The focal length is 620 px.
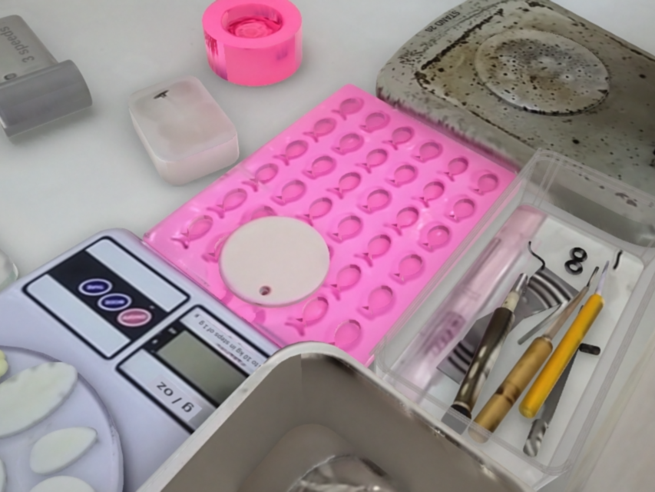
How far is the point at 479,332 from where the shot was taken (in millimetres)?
345

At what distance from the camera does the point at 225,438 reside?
0.249 meters

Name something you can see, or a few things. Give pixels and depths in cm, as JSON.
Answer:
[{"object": "translucent square mold", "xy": [203, 148], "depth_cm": 40.2}, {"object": "grey handheld fan", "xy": [10, 80], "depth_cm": 42.1}, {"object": "pink round mold", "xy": [259, 31], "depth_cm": 48.0}, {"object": "off-white round disc", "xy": [274, 265], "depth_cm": 35.7}]

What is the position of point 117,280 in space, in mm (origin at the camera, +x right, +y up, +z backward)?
(-116, -19, -345)

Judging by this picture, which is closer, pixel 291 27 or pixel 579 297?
pixel 579 297

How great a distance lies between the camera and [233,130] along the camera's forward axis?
0.414 metres

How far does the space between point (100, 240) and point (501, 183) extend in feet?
0.834

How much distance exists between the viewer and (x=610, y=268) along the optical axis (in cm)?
37.8

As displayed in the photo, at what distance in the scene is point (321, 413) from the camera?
298 millimetres

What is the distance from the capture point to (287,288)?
34.8cm

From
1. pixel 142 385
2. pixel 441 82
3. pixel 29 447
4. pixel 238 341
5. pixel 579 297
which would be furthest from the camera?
pixel 441 82

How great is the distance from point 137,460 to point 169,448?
0.014 m

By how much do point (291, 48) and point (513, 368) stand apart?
0.938 ft

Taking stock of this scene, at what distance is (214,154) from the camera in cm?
40.9

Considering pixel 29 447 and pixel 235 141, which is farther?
pixel 235 141

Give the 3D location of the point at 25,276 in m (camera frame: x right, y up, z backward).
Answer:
(-0.163, -0.016, -0.339)

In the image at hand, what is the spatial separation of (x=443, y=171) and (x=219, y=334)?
0.186 m

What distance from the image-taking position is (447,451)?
0.244 m
